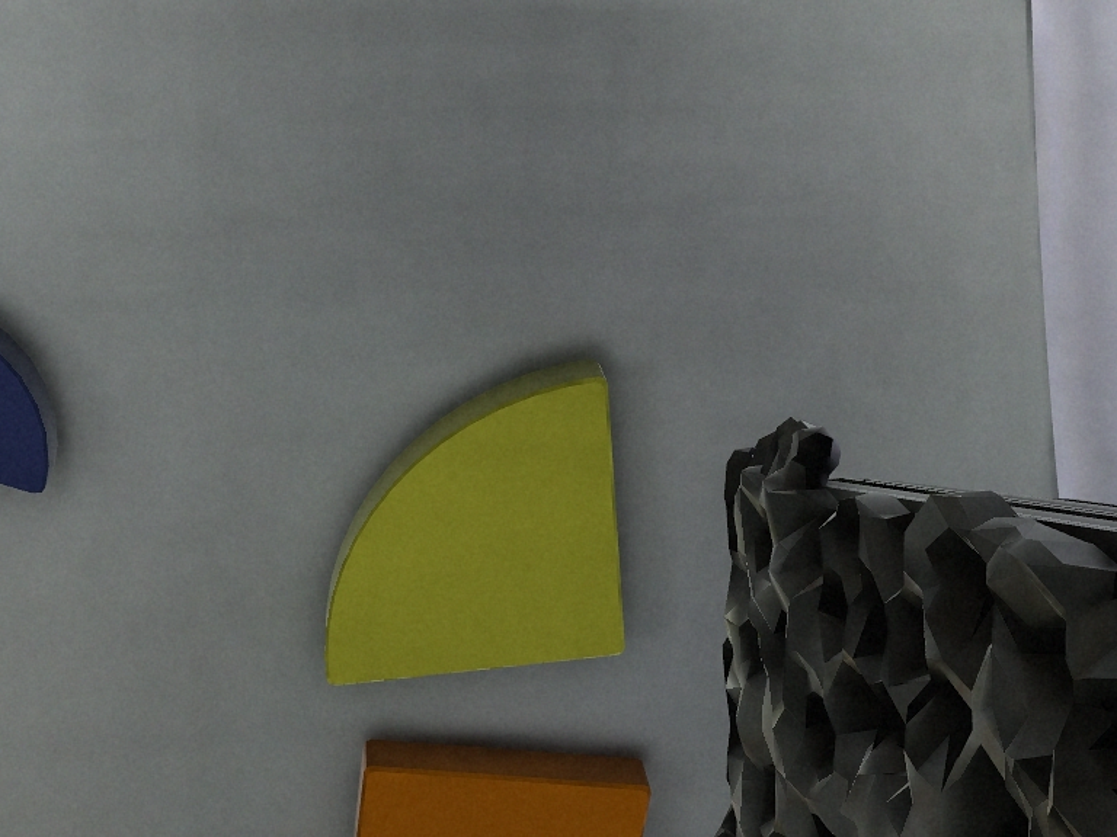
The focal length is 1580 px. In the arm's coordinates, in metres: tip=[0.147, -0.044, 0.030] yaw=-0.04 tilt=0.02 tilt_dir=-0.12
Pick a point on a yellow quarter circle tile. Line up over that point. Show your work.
Yellow quarter circle tile: at (466, 520)
Spot straight below the gripper: (322, 263)
Offset right in the image ~ 0.011 m
Offset up in the image ~ -0.021 m
Image right, in the arm's axes = (cos(yaw), sin(yaw)) = (cos(-0.04), sin(-0.04)) = (0.999, -0.040)
Image up, in the arm's axes = (-sin(yaw), cos(yaw)) = (0.040, 0.999)
Move = offset right * image right + offset up * image up = 0.011 * (0.999, -0.040) + (-0.021) * (0.040, 0.999) = (0.010, -0.021) m
Goal = tip + move = (0.147, -0.044) + (0.010, -0.021) = (0.157, -0.065) m
Length of the move = sqrt(0.010**2 + (-0.021)**2) = 0.023 m
Lined up to begin with (within 0.02 m)? 0.023 >= 0.02, so no
